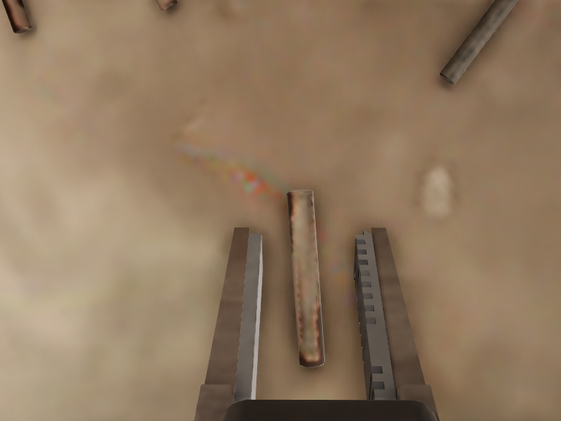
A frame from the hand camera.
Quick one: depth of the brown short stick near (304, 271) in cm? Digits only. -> 18.5
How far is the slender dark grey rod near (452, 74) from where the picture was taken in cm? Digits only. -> 18.0
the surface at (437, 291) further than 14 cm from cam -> yes
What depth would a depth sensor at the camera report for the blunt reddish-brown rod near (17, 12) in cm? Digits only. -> 18.0
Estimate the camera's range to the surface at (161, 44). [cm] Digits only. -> 18.5
